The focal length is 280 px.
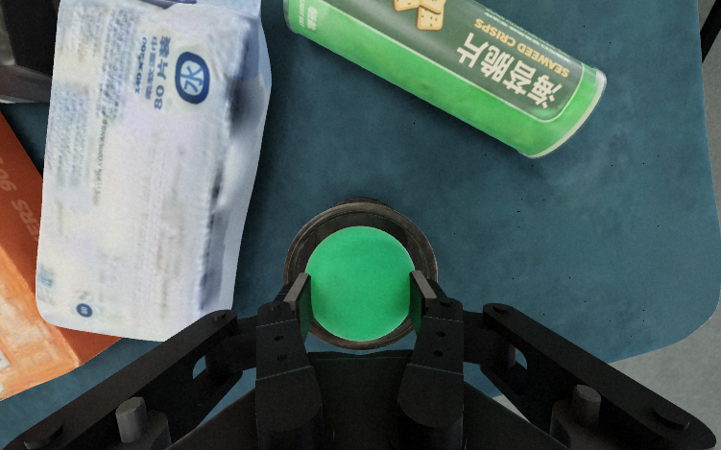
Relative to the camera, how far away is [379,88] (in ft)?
0.748

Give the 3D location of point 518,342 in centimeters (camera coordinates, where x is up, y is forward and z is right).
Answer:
(-3.6, 8.6, 4.8)

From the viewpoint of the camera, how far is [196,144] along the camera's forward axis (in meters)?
0.161

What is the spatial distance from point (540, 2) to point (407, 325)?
0.262 m

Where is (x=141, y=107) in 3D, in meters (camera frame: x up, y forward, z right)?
(0.064, 0.156, -0.120)

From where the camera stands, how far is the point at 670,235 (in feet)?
0.815

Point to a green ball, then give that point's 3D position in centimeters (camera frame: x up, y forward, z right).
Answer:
(367, 295), at (-3.2, 13.0, 0.3)

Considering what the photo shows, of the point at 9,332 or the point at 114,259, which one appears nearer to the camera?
the point at 114,259

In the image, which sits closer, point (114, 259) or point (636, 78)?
point (114, 259)

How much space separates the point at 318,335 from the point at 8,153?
284 mm

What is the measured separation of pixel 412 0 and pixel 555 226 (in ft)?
0.695

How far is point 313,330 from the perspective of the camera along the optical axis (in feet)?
0.566

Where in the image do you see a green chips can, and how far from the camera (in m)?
(465, 54), 0.165 m

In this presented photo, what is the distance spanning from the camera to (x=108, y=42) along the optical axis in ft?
0.502

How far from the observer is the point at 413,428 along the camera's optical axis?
49 millimetres

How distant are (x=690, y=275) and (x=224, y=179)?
0.402 m

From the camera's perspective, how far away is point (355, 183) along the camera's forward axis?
9.53 inches

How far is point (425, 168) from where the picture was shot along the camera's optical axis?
9.42 inches

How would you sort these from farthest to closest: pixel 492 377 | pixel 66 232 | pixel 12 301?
pixel 12 301
pixel 66 232
pixel 492 377
